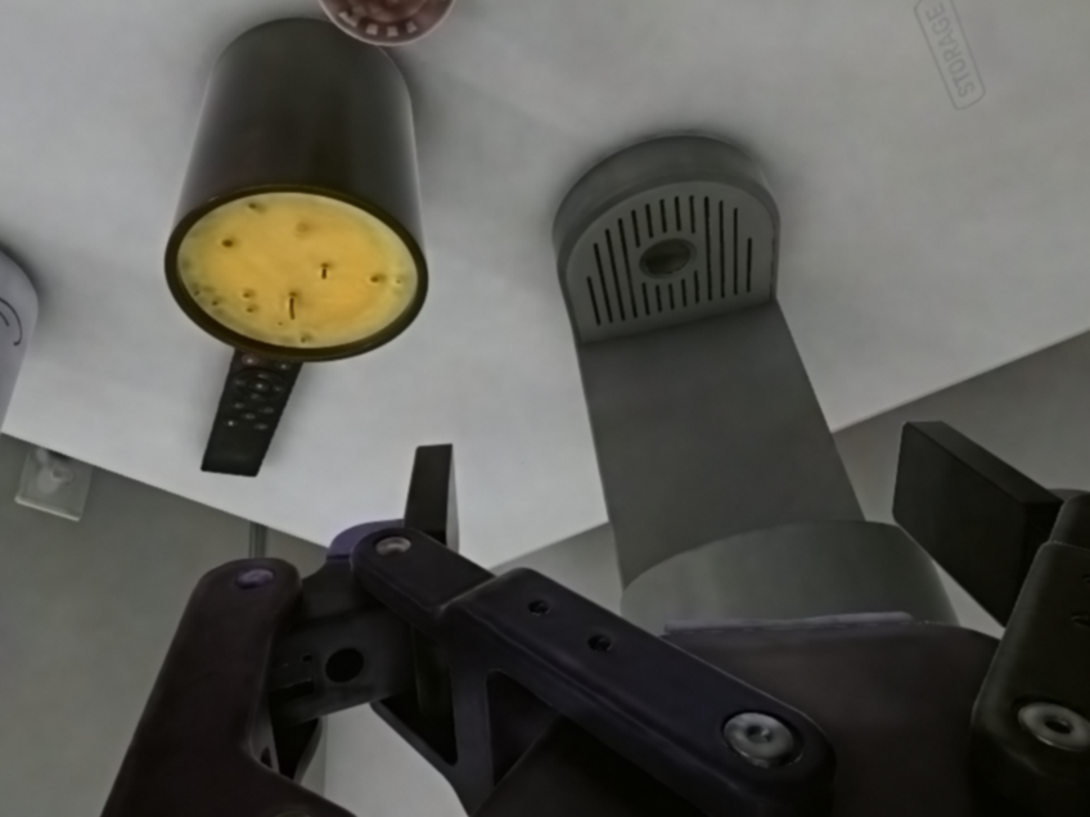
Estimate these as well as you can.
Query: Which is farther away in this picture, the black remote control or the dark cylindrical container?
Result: The black remote control is more distant.
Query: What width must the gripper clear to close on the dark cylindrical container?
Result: 8.1 cm
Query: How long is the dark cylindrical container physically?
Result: Estimated 12.9 cm.
